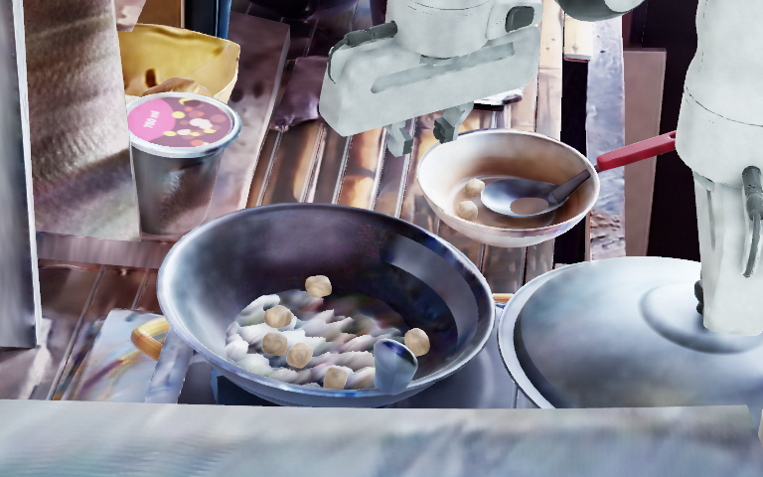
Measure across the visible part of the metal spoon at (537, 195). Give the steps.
Physical span ≈ 9.7 cm
Edge pixels: (483, 202), (573, 191)
Span in pixels = √((573 - 483)² + (202 - 191)²) = 91 px
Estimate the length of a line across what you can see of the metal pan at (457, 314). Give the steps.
Physical span ≈ 27.2 cm
Edge pixels: (159, 302), (495, 307)
Span in pixels = √((495 - 159)² + (307 - 302)²) = 336 px
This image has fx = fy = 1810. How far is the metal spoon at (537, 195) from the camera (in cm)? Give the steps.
Distance = focal length × physical span / span in pixels = 1810 × 9.7 / 91 = 192.9 cm
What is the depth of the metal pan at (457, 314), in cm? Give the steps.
Distance = focal length × physical span / span in pixels = 1810 × 27.2 / 336 = 146.5 cm
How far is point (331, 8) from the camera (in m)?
2.265
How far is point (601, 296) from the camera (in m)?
1.243
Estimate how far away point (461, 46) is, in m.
1.471
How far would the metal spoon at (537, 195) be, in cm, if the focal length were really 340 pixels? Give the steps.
Distance = focal length × physical span / span in pixels = 340 × 9.7 / 91 = 36.2 cm
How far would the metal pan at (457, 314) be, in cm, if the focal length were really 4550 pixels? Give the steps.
Distance = focal length × physical span / span in pixels = 4550 × 27.2 / 336 = 368.3 cm
